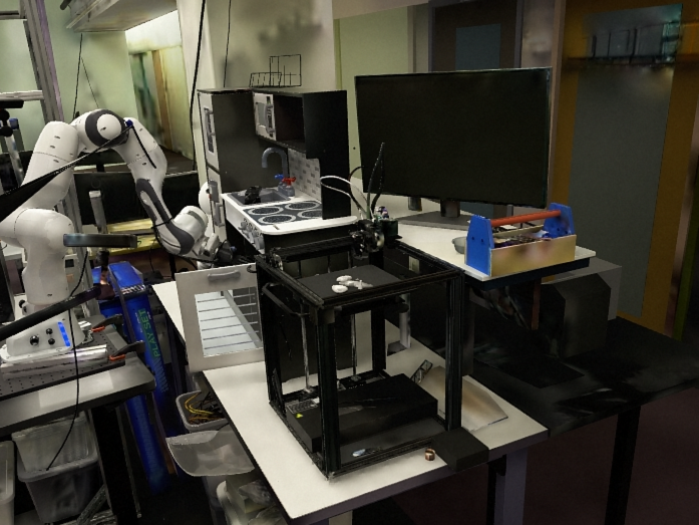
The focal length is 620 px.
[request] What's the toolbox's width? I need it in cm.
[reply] 13cm
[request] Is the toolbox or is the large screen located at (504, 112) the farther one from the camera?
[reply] the large screen
